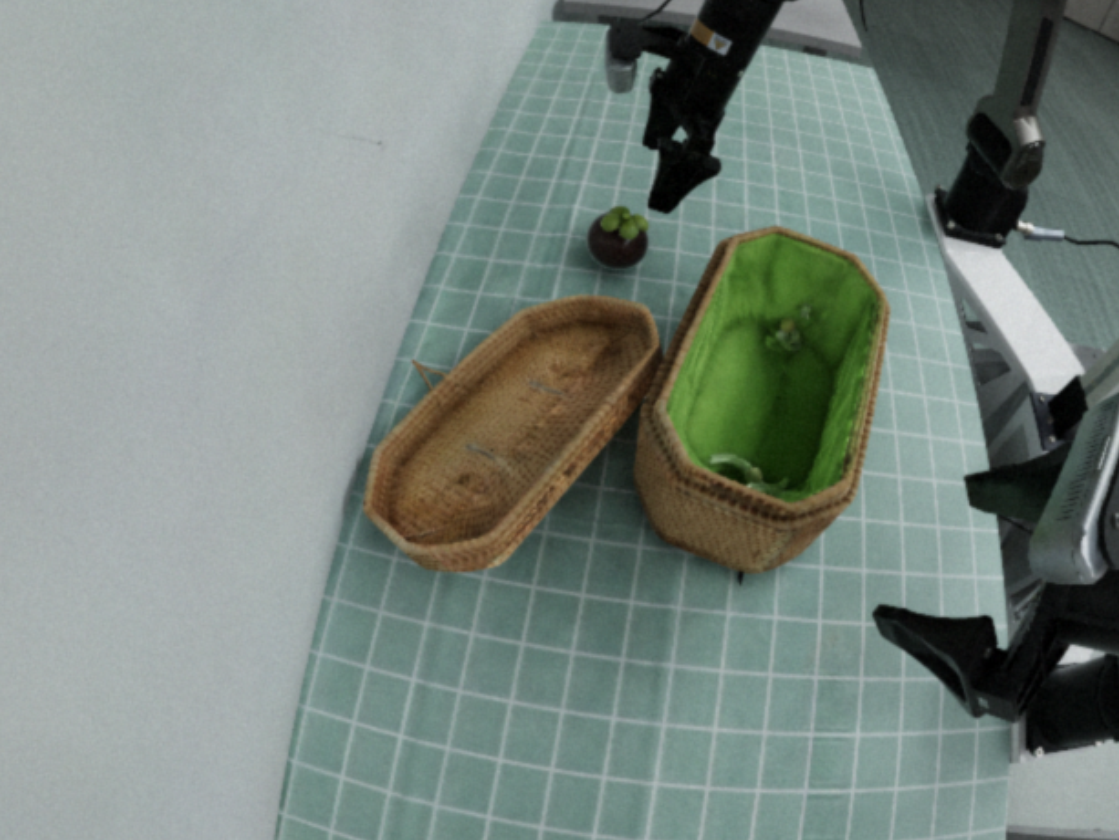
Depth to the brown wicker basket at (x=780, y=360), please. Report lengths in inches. 22
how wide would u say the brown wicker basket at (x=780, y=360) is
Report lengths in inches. 6
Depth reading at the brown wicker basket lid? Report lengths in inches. 21
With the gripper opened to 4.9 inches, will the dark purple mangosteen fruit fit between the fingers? yes
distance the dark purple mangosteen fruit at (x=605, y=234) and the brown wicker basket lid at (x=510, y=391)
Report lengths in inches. 7
